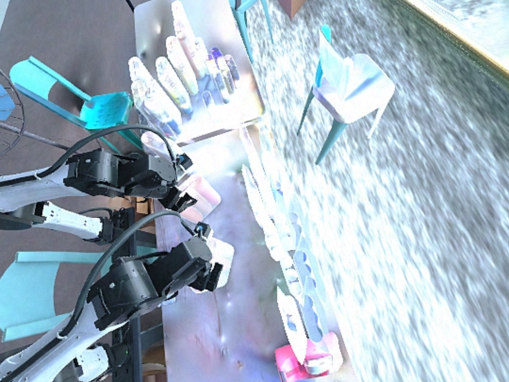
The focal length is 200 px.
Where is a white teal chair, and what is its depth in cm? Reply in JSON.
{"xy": [363, 88], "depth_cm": 118.6}
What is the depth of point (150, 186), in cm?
43.7
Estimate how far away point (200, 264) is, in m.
0.356
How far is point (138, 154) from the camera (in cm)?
185.5
